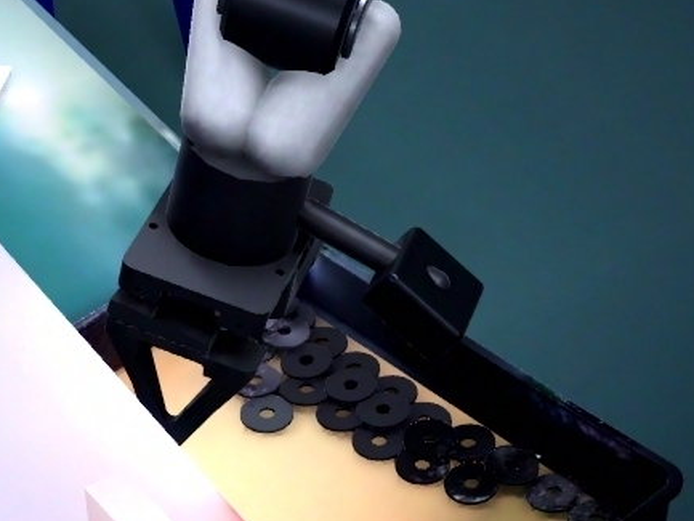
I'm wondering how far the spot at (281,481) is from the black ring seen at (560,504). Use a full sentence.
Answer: The actual distance between the black ring seen at (560,504) and the spot at (281,481) is close to 0.15m.
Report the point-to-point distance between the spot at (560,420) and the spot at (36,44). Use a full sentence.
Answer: The distance from the spot at (560,420) to the spot at (36,44) is 0.50m.
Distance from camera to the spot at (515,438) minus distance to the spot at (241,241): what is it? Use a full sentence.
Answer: The range offset of the spot at (515,438) beyond the spot at (241,241) is 0.32m.
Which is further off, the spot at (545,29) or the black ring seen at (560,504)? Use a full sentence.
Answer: Depth comparison of the spot at (545,29) and the black ring seen at (560,504): the farther is the spot at (545,29).
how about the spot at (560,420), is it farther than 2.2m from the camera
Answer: no
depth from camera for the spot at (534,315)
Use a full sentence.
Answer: Along the camera's viewing axis, the spot at (534,315) is 2.57m out.
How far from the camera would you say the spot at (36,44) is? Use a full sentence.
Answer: The camera is separated from the spot at (36,44) by 1.67m.
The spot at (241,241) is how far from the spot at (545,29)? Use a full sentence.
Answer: The segment joining the spot at (545,29) and the spot at (241,241) has a length of 1.93m.
